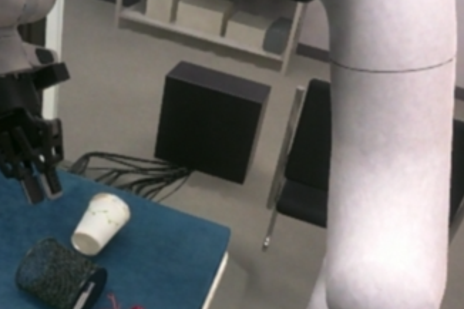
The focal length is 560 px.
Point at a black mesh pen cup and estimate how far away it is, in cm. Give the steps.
Pixel: (87, 286)
Opposite edges: (24, 257), (99, 298)
Size in pixels = sqrt((99 - 24)^2 + (298 - 257)^2) = 85 px
Physical size: about 12.9 cm
Distance from the camera = focal length * physical size / size in pixels = 560 * 12.9 / 85 = 85.0 cm
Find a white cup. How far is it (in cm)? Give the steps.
Pixel: (106, 217)
Opposite edges: (74, 247), (120, 199)
Size in pixels = sqrt((120 - 74)^2 + (247 - 199)^2) = 66 px
Physical size: about 10.8 cm
Distance from the camera = focal length * physical size / size in pixels = 560 * 10.8 / 66 = 91.6 cm
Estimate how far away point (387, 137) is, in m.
0.47
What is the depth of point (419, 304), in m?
0.46
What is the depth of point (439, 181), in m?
0.49
